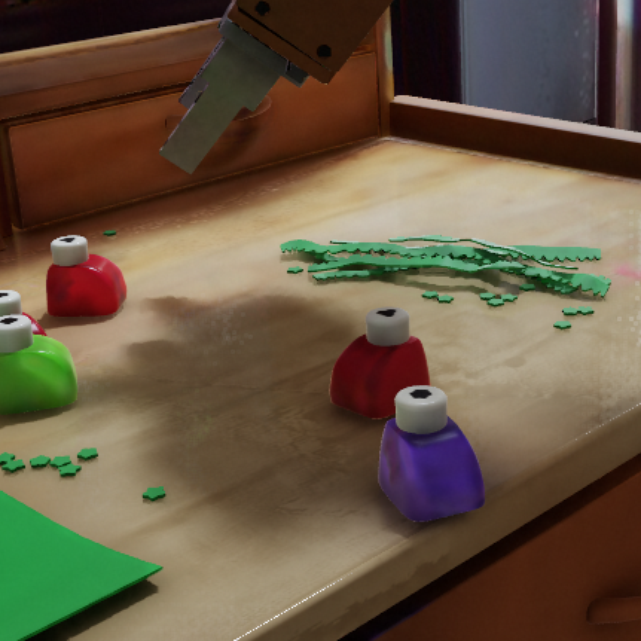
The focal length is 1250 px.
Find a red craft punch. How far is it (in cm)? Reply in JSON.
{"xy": [390, 351], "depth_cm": 42.8}
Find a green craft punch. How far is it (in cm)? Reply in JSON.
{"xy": [49, 384], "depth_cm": 44.7}
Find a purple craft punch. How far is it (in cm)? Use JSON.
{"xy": [433, 470], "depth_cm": 35.8}
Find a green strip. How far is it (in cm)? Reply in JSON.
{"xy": [561, 255], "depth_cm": 57.5}
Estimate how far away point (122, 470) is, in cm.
40.3
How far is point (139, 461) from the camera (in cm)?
40.8
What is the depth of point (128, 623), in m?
0.32
